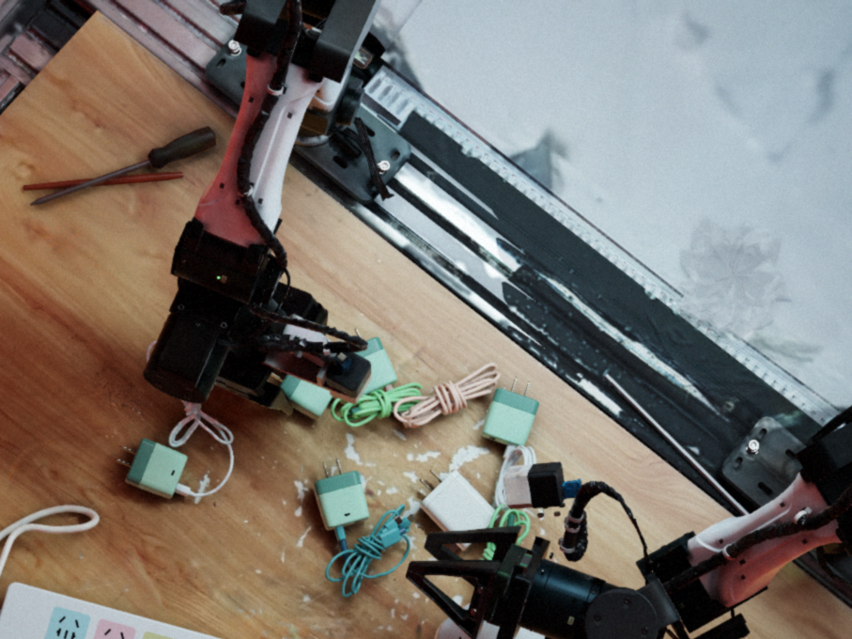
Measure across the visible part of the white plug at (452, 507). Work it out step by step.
Actual size ≈ 4.8 cm
Edge pixels: (439, 526), (470, 484)
Apparent size = sqrt((470 - 439)^2 + (526 - 484)^2) = 52 px
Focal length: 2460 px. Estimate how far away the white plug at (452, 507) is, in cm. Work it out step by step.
Distance = focal length * actual size / apparent size = 2460 * 4.8 / 52 = 227.1 cm
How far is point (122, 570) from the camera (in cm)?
222.6
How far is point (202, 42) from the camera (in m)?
2.338
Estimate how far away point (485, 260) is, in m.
2.303
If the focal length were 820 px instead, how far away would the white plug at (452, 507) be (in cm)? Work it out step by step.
Distance = focal length * actual size / apparent size = 820 * 4.8 / 52 = 75.7 cm
